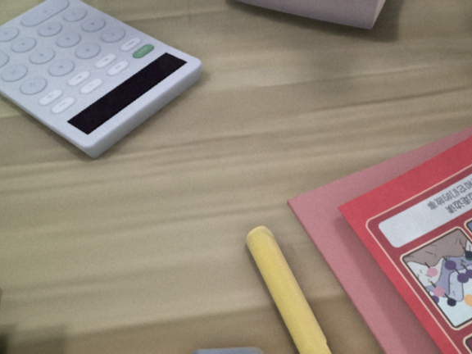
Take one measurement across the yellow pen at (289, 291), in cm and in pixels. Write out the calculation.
True span ≈ 1.2 cm
Edge pixels: (274, 299), (299, 287)
Apparent span = √((299 − 274)² + (299 − 287)²) = 28 px
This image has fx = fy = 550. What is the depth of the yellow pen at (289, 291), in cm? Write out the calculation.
Depth = focal length × true span ÷ apparent span = 550 × 1.2 ÷ 28 = 23.6 cm
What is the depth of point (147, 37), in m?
0.35
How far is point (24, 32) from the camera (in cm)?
35.7
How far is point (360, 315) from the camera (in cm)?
23.6
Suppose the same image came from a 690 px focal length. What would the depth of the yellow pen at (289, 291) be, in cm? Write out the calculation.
Depth = focal length × true span ÷ apparent span = 690 × 1.2 ÷ 28 = 29.6 cm
